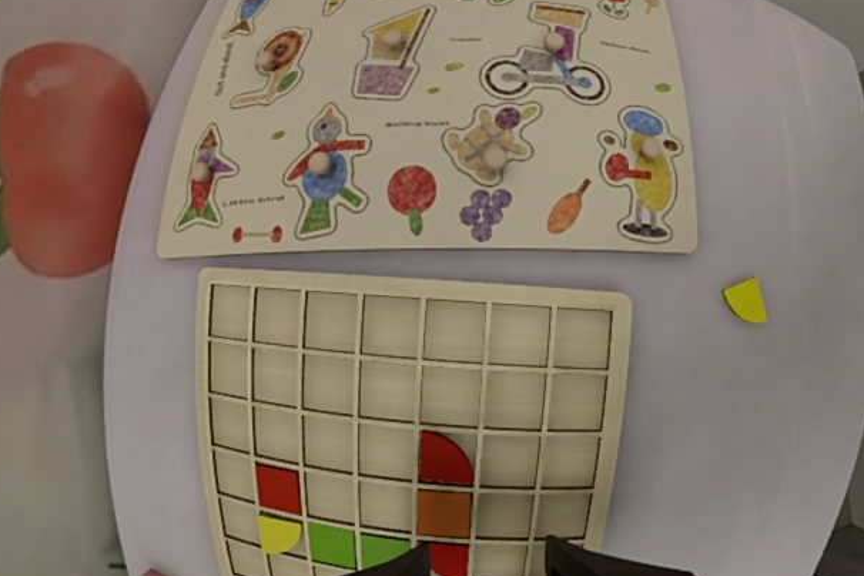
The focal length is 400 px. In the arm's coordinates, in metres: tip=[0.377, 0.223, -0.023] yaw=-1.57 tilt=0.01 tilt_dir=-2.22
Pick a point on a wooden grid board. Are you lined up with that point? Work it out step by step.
Wooden grid board: at (559, 358)
Spot straight below the gripper: (485, 507)
Error right in the image ~ 0.032 m
Error up in the image ~ 0.072 m
Image right, in the arm's axes = (cos(yaw), sin(yaw)) = (cos(-1.57), sin(-1.57)) = (0.001, -1.000)
Image up, in the arm's axes = (-sin(yaw), cos(yaw)) = (1.000, 0.001)
Move = error right * image right + error up * image up = 0.032 * (0.001, -1.000) + 0.072 * (1.000, 0.001) = (0.072, -0.032) m
New position = tip + move = (0.377, 0.223) + (0.072, -0.032) = (0.449, 0.191) m
Distance to move = sqrt(0.072**2 + (-0.032)**2) = 0.079 m
Lined up (within 0.02 m)? 0.079 >= 0.02, so no
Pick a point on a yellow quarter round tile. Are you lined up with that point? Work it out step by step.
Yellow quarter round tile: at (742, 304)
Spot straight below the gripper: (485, 507)
Error right in the image ~ 0.134 m
Error up in the image ~ 0.096 m
Image right, in the arm's axes = (cos(yaw), sin(yaw)) = (cos(-1.57), sin(-1.57)) = (0.001, -1.000)
Image up, in the arm's axes = (-sin(yaw), cos(yaw)) = (1.000, 0.001)
Move = error right * image right + error up * image up = 0.134 * (0.001, -1.000) + 0.096 * (1.000, 0.001) = (0.096, -0.134) m
New position = tip + move = (0.377, 0.223) + (0.096, -0.134) = (0.473, 0.089) m
Distance to move = sqrt(0.096**2 + (-0.134)**2) = 0.165 m
Lined up (within 0.02 m)? 0.165 >= 0.02, so no
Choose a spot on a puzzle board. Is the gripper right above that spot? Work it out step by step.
Puzzle board: at (455, 207)
Spot straight below the gripper: (485, 507)
Error right in the image ~ -0.014 m
Error up in the image ~ 0.138 m
Image right, in the arm's axes = (cos(yaw), sin(yaw)) = (cos(-1.57), sin(-1.57)) = (0.001, -1.000)
Image up, in the arm's axes = (-sin(yaw), cos(yaw)) = (1.000, 0.001)
Move = error right * image right + error up * image up = -0.014 * (0.001, -1.000) + 0.138 * (1.000, 0.001) = (0.138, 0.014) m
New position = tip + move = (0.377, 0.223) + (0.138, 0.014) = (0.515, 0.237) m
Distance to move = sqrt(0.138**2 + 0.014**2) = 0.139 m
Lined up (within 0.02 m)? 0.139 >= 0.02, so no
